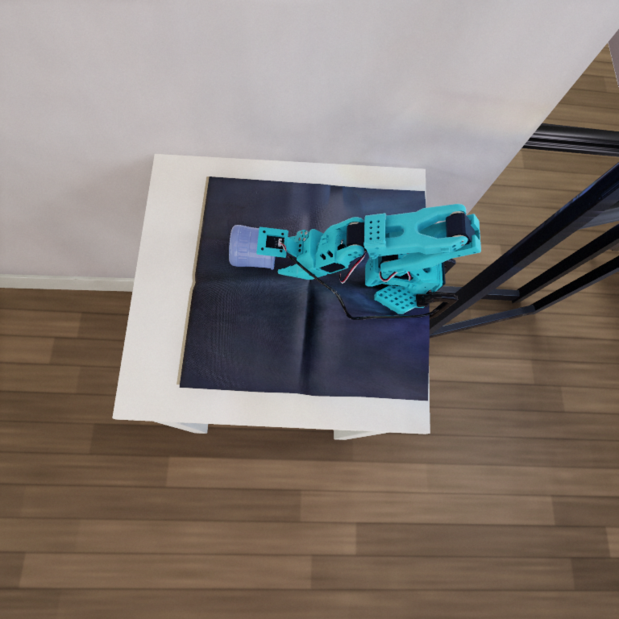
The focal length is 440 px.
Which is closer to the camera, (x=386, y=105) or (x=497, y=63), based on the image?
(x=497, y=63)

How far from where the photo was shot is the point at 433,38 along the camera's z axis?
59.6 centimetres

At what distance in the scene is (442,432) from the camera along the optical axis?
1.452m

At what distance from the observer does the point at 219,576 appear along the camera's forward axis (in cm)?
126.8

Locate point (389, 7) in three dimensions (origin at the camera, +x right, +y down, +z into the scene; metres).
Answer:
(0.100, -0.378, 0.555)

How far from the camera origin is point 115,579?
4.075ft

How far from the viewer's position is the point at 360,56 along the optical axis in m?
0.624

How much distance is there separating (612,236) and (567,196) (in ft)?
2.415

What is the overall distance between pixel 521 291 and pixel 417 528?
2.847ft

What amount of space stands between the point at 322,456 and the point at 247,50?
1.140m

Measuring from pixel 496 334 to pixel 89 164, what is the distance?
1357mm

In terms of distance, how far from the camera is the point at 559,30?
1.921 feet

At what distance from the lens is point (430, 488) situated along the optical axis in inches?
54.91

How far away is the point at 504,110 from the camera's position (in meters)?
0.722

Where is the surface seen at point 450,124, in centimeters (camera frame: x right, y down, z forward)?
(24.0, -31.4, 75.3)

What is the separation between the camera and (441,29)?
58.4cm

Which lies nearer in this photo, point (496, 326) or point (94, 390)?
point (94, 390)

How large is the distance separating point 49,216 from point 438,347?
4.003 feet

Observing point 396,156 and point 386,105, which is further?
point 396,156

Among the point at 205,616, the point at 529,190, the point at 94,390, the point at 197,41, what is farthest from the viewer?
the point at 529,190

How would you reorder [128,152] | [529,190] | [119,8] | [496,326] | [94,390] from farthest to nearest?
[529,190] > [496,326] > [94,390] > [128,152] > [119,8]

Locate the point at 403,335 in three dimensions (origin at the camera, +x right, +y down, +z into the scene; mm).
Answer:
(161, 45, 760)

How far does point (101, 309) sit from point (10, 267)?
28.0cm
